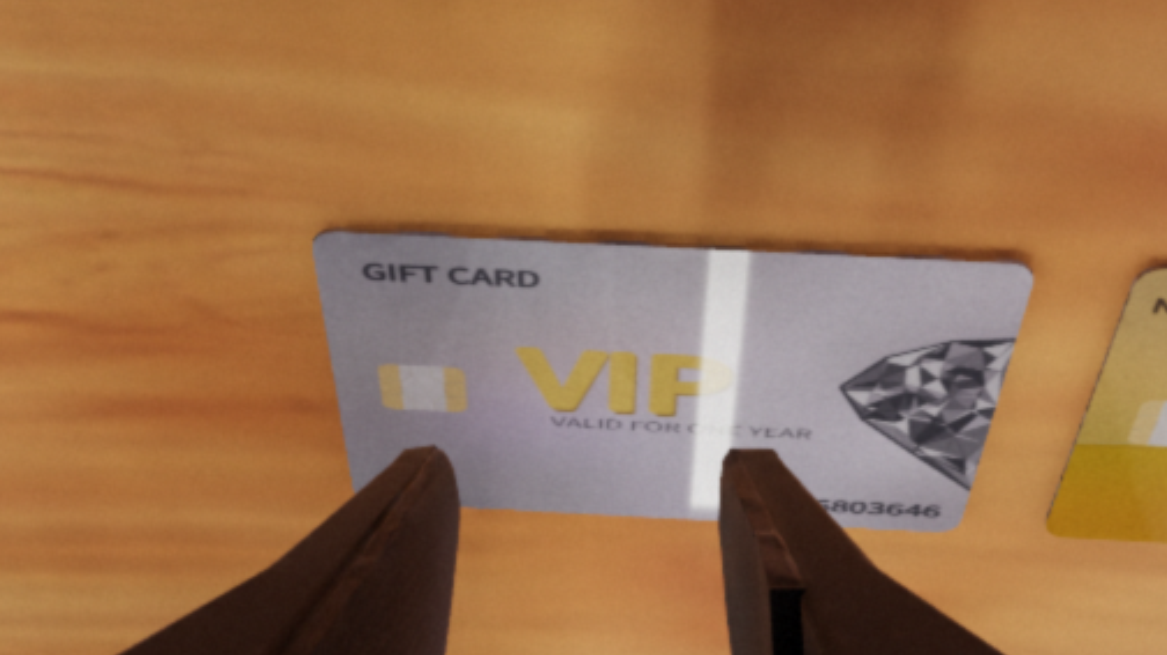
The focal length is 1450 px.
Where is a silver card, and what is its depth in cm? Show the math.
Position in the image: (813, 362)
Opposite edges: (331, 365), (997, 396)
Size in pixels = sqrt((997 - 331)^2 + (396 - 365)^2) = 667 px
Physical size ≈ 8.5 cm
Depth = focal length * physical size / size in pixels = 1450 * 8.5 / 667 = 18.5 cm
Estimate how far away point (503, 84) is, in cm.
15.7
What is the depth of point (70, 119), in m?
0.16
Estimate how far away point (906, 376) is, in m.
0.18
